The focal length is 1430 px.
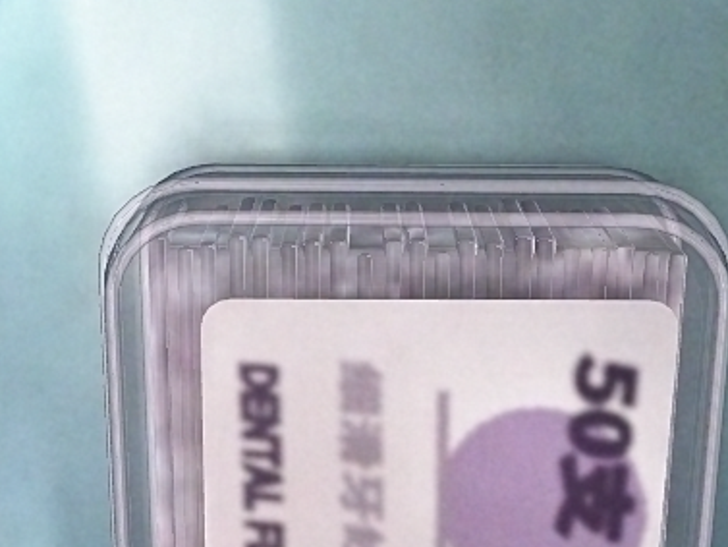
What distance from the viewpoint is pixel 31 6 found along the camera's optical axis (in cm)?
15.9

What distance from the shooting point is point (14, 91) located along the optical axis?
161mm

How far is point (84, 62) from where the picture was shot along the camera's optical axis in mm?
160

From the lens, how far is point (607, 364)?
14.0 cm

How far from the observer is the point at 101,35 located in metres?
0.16

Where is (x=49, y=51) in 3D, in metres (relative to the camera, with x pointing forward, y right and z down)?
(0.160, -0.035, -0.025)

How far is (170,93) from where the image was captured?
0.16 m

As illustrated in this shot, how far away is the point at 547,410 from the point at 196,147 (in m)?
0.05

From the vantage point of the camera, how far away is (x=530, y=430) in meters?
0.14

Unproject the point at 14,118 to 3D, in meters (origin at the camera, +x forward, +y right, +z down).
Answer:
(0.162, -0.039, -0.017)

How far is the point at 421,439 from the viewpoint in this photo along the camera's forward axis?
0.14m

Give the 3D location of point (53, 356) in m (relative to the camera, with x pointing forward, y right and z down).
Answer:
(0.169, -0.037, 0.010)

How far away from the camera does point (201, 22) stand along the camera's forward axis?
159 millimetres
